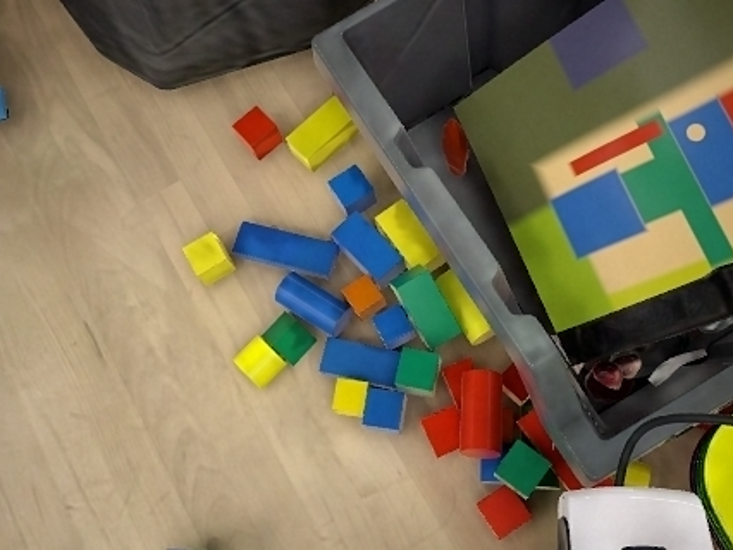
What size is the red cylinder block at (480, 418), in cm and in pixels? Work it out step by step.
Real size ≈ 6.4 cm
Edges: (480, 369), (480, 458)
Size in pixels = 458 - 369 = 89 px
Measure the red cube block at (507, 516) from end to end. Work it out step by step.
Real size ≈ 3.0 cm
Edges: (492, 493), (516, 529)
Size in pixels = √((516 - 492)² + (529 - 493)²) = 43 px
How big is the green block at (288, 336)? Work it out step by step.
Real size ≈ 3.8 cm
Edges: (273, 322), (305, 353)
Size in pixels = √((305 - 273)² + (353 - 322)²) = 45 px
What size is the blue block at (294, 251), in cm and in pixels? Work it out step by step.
Real size ≈ 9.1 cm
Edges: (235, 237), (335, 262)
Size in pixels = √((335 - 235)² + (262 - 237)²) = 103 px
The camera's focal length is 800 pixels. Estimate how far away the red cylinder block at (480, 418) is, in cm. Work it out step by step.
Depth = focal length × real size / size in pixels = 800 × 6.4 / 89 = 57.5 cm
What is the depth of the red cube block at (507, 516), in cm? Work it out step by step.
Depth = focal length × real size / size in pixels = 800 × 3.0 / 43 = 55.8 cm
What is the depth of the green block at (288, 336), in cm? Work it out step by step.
Depth = focal length × real size / size in pixels = 800 × 3.8 / 45 = 67.6 cm
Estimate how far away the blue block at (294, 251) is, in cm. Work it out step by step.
Depth = focal length × real size / size in pixels = 800 × 9.1 / 103 = 70.7 cm
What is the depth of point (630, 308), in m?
0.494
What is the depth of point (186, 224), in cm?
71.6
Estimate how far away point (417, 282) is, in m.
0.616
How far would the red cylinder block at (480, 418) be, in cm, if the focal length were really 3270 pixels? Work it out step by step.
Depth = focal length × real size / size in pixels = 3270 × 6.4 / 89 = 235.1 cm
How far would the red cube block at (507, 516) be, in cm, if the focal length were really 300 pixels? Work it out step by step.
Depth = focal length × real size / size in pixels = 300 × 3.0 / 43 = 20.9 cm
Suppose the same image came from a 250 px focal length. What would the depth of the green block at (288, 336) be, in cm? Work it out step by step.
Depth = focal length × real size / size in pixels = 250 × 3.8 / 45 = 21.1 cm
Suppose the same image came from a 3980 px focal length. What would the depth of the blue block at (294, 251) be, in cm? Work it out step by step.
Depth = focal length × real size / size in pixels = 3980 × 9.1 / 103 = 351.6 cm
